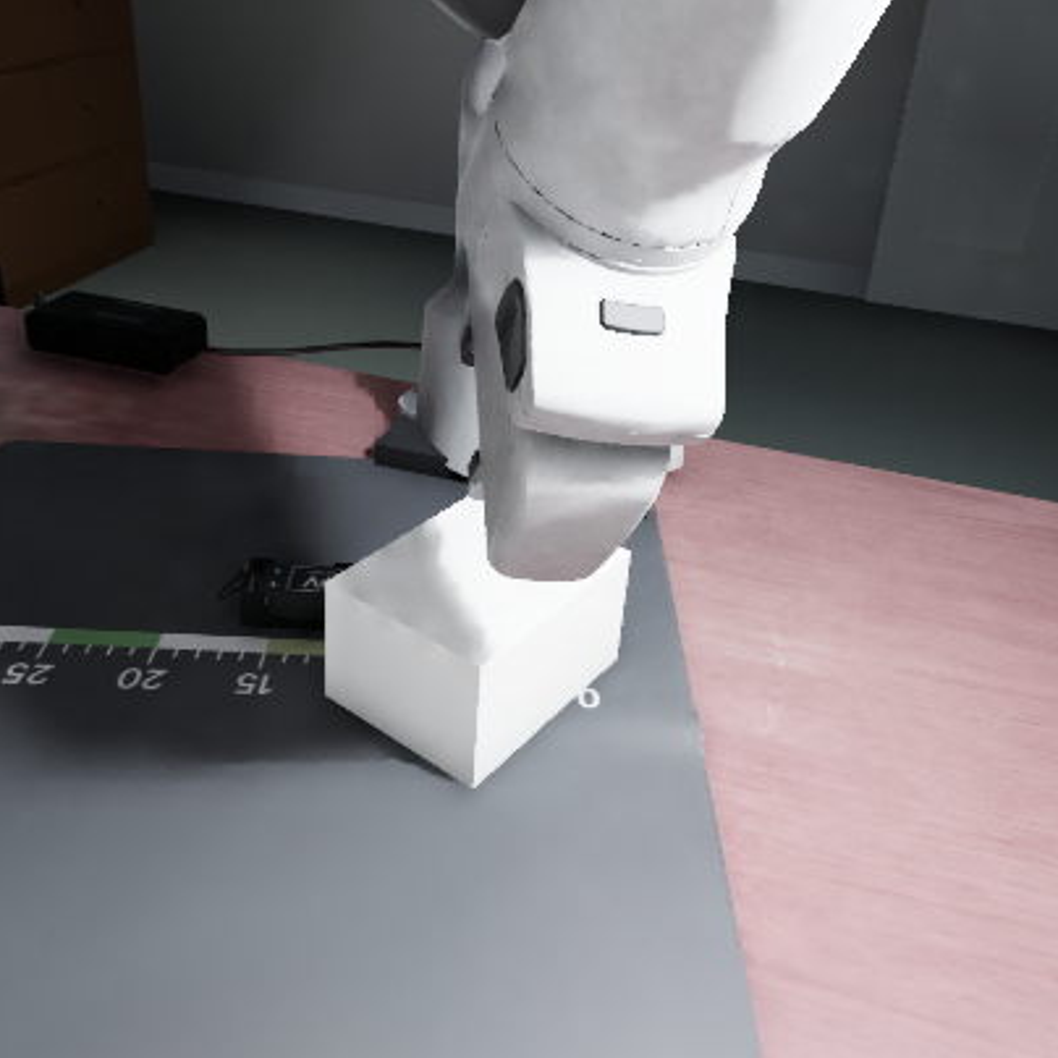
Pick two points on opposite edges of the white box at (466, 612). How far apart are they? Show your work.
Real size: about 10.4 cm
Edges: (398, 537), (557, 712)
Size in pixels = sqrt((557 - 398)^2 + (712 - 537)^2) = 236 px
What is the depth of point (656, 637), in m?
0.540
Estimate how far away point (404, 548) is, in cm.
48.6
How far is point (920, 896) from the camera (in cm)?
41.5
